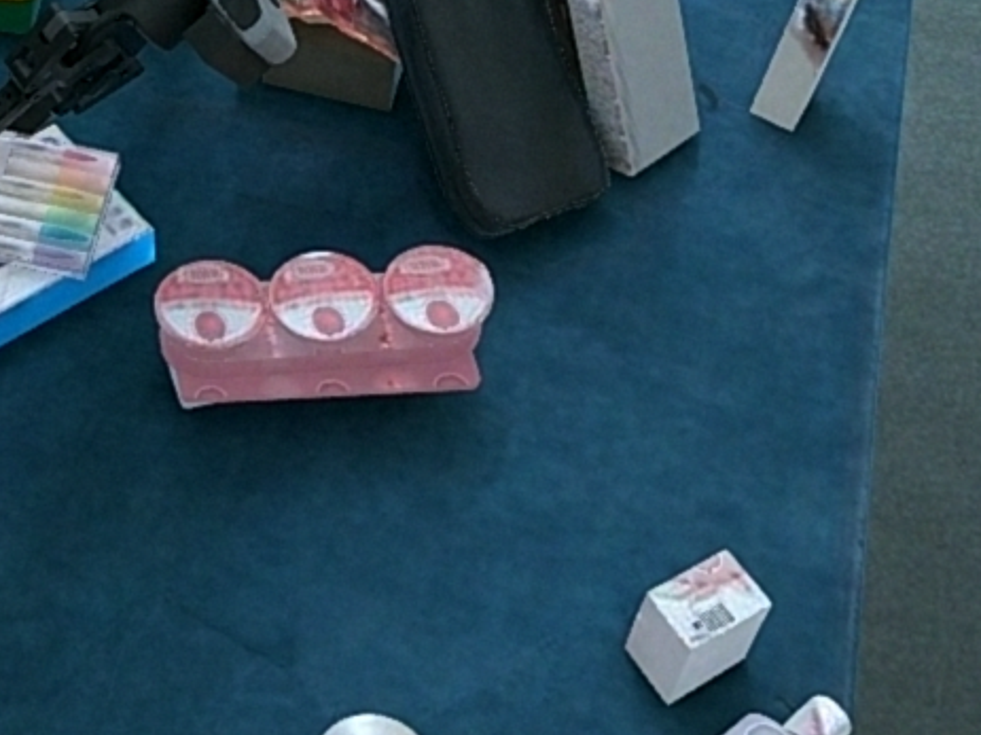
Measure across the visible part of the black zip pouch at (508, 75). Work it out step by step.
Actual size ~ 11.2 cm
Edges: (415, 108), (563, 56)
Apparent size = sqrt((563 - 415)**2 + (108 - 56)**2) = 157 px
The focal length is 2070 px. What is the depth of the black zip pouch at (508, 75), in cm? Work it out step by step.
Distance from the camera = focal length * actual size / apparent size = 2070 * 11.2 / 157 = 147.7 cm
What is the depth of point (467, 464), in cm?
135.9
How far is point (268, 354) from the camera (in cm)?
131.1
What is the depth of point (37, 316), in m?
1.389
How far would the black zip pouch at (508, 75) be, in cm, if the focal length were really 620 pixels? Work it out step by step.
Distance from the camera = focal length * actual size / apparent size = 620 * 11.2 / 157 = 44.2 cm
